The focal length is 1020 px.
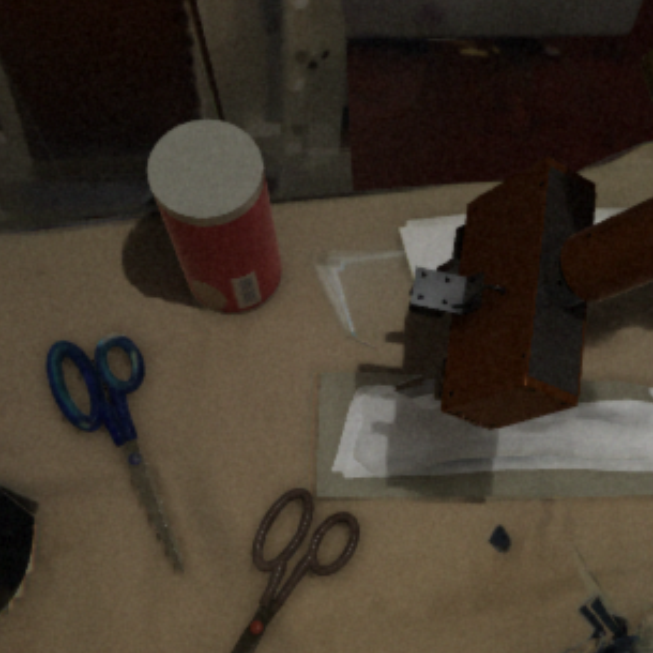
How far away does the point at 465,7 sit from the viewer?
1.819m

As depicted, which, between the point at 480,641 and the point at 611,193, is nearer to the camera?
the point at 480,641

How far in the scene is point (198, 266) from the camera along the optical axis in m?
0.797

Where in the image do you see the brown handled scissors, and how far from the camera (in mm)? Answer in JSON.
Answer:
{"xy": [277, 570], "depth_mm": 768}

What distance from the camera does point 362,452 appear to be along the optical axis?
2.655 ft

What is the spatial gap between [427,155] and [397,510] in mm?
1169

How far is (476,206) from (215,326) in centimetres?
27.0

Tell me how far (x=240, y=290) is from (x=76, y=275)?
0.155m

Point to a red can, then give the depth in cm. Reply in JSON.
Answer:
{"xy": [217, 255], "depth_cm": 77.3}

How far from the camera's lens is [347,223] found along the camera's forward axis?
2.953 ft

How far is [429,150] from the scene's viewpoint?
186.7 cm

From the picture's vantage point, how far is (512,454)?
0.799m

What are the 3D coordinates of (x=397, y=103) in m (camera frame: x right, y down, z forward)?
(0.132, -0.409, 1.911)

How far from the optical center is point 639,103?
74.50 inches

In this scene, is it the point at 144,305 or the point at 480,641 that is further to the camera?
the point at 144,305

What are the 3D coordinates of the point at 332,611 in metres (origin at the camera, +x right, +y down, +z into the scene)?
(0.004, 0.216, 0.765)

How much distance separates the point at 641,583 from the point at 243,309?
39.0 cm

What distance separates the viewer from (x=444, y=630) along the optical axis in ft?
2.475
